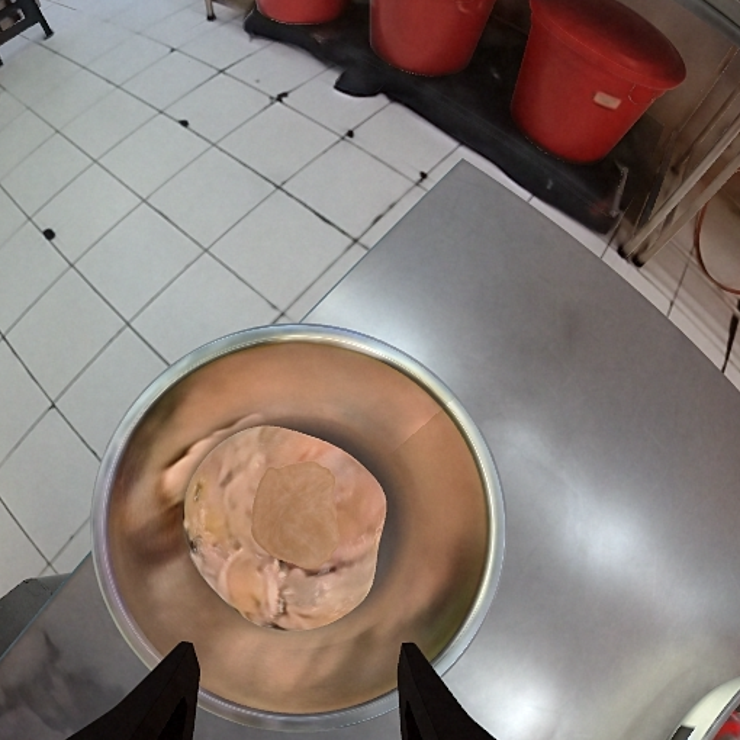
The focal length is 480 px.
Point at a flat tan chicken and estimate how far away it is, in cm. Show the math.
Position in the image: (288, 508)
Edges: (295, 463), (295, 564)
Size in pixels = 564 - 463 = 101 px
Physical size ~ 4.7 cm
Depth = focal length * physical size / size in pixels = 480 * 4.7 / 101 = 22.3 cm
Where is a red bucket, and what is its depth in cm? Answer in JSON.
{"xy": [420, 23], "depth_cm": 118.4}
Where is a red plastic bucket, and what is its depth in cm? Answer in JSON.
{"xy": [566, 61], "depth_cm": 96.1}
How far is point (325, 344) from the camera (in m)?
0.207
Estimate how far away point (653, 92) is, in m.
0.919
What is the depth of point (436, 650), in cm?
17.0
